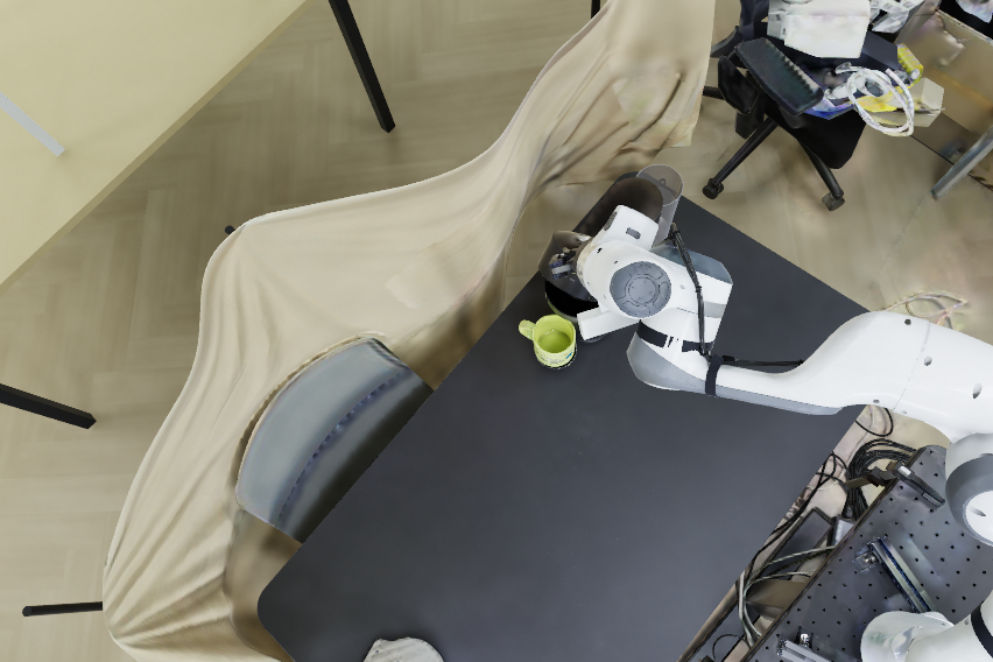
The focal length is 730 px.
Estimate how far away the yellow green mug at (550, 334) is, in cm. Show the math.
Real span ≈ 11.0 cm
Edges: (540, 319), (568, 361)
Apparent span = sqrt((568 - 540)^2 + (361 - 319)^2) = 50 px
Depth = focal length * real span / apparent span = 730 * 11.0 / 50 = 160.6 cm
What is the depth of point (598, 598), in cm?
141.3
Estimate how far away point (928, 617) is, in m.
1.214
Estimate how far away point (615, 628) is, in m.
1.391
